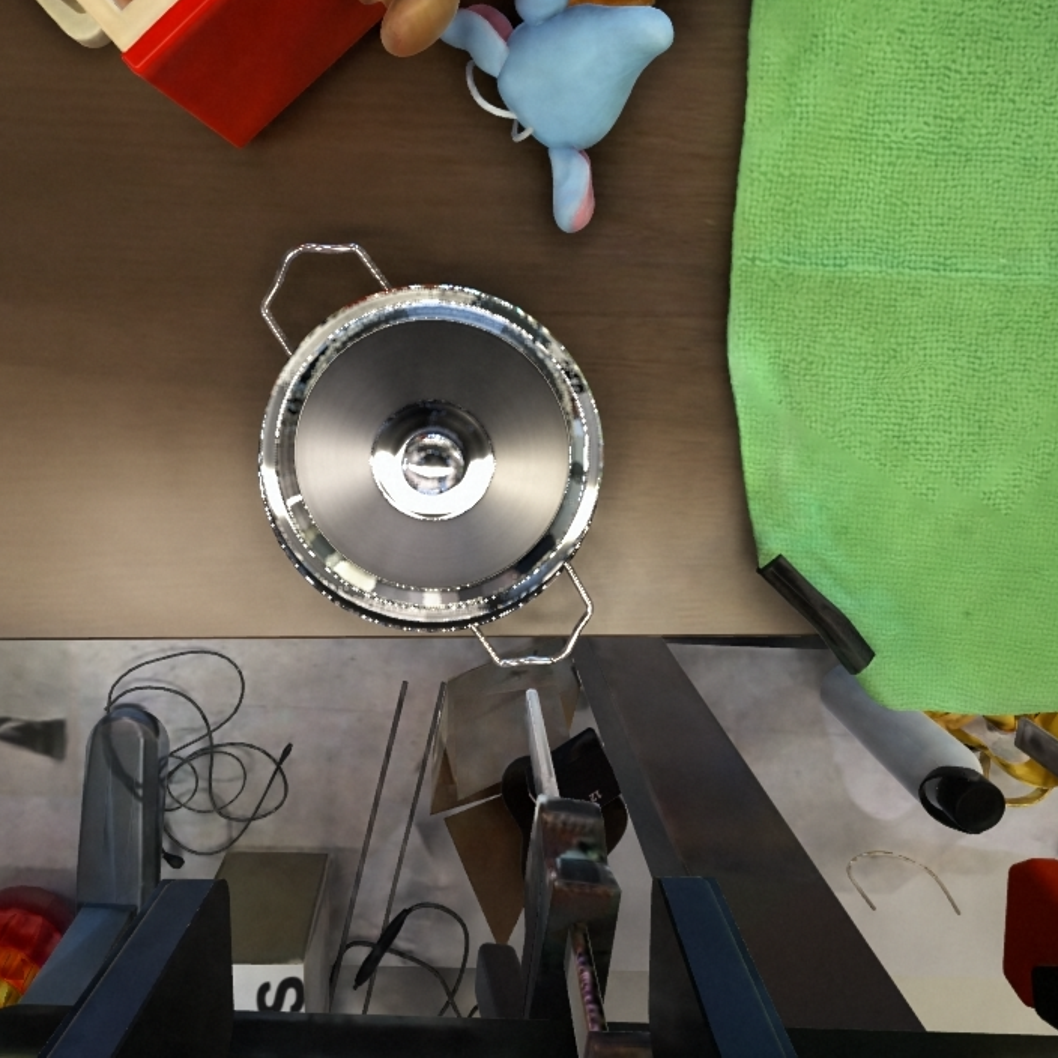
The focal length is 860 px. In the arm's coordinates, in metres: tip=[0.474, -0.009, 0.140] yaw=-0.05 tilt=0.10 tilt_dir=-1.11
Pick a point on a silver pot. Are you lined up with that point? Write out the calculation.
Silver pot: pixel (314, 579)
Spot straight below the gripper: (454, 585)
Offset right in the image ~ -0.041 m
Offset up in the image ~ 0.003 m
Image right, in the arm's axes = (cos(yaw), sin(yaw)) = (cos(-0.05), sin(-0.05)) = (0.999, -0.050)
Image up, in the arm's axes = (-sin(yaw), cos(yaw)) = (0.050, 0.999)
Move = offset right * image right + offset up * image up = -0.041 * (0.999, -0.050) + 0.003 * (0.050, 0.999) = (-0.041, 0.005) m
Goal = tip + move = (0.474, -0.009) + (-0.041, 0.005) = (0.433, -0.004) m
Length of the move = sqrt((-0.041)**2 + 0.005**2) = 0.041 m
Lined up (within 0.02 m)? 0.041 >= 0.02, so no
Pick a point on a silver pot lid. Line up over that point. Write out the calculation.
Silver pot lid: pixel (386, 432)
Spot straight below the gripper: (454, 585)
Offset right in the image ~ -0.018 m
Offset up in the image ~ 0.047 m
Image right, in the arm's axes = (cos(yaw), sin(yaw)) = (cos(-0.05), sin(-0.05)) = (0.999, -0.050)
Image up, in the arm's axes = (-sin(yaw), cos(yaw)) = (0.050, 0.999)
Move = offset right * image right + offset up * image up = -0.018 * (0.999, -0.050) + 0.047 * (0.050, 0.999) = (-0.016, 0.048) m
Goal = tip + move = (0.474, -0.009) + (-0.016, 0.048) = (0.458, 0.039) m
Length of the move = sqrt((-0.016)**2 + 0.048**2) = 0.051 m
Lined up already (within 0.02 m)? 0.051 >= 0.02, so no
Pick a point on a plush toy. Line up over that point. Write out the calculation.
Plush toy: pixel (573, 8)
Spot straight below the gripper: (454, 585)
Offset right in the image ~ 0.034 m
Offset up in the image ~ 0.162 m
Image right, in the arm's axes = (cos(yaw), sin(yaw)) = (cos(-0.05), sin(-0.05)) = (0.999, -0.050)
Image up, in the arm's axes = (-sin(yaw), cos(yaw)) = (0.050, 0.999)
Move = offset right * image right + offset up * image up = 0.034 * (0.999, -0.050) + 0.162 * (0.050, 0.999) = (0.042, 0.160) m
Goal = tip + move = (0.474, -0.009) + (0.042, 0.160) = (0.516, 0.151) m
Length of the move = sqrt(0.042**2 + 0.160**2) = 0.165 m
Lined up already (within 0.02 m)? 0.165 >= 0.02, so no
